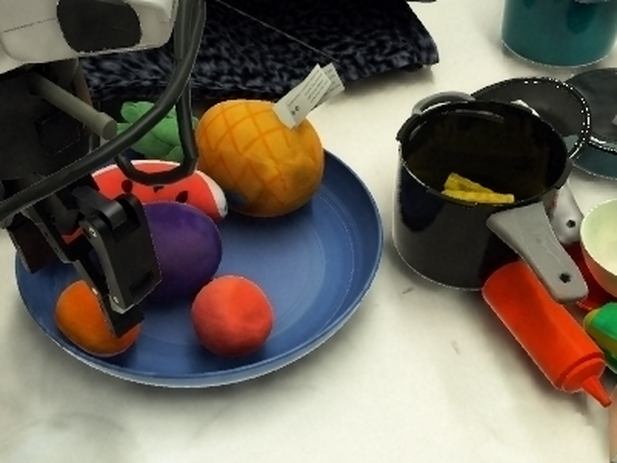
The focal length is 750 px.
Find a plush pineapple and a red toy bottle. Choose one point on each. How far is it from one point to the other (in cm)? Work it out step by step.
Plush pineapple: pixel (273, 142), depth ~ 50.8 cm
Red toy bottle: pixel (545, 343), depth ~ 45.9 cm
Gap across the image ~ 21.5 cm
Depth gap = 50.8 - 45.9 = 4.9 cm
Straight-line distance = sqrt(gap across the image**2 + depth gap**2) = sqrt(21.5**2 + 4.9**2) = 22.1 cm
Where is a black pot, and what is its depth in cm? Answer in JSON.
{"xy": [506, 151], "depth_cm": 55.0}
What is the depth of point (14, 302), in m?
0.532
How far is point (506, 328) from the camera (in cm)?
50.5
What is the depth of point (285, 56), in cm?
66.8
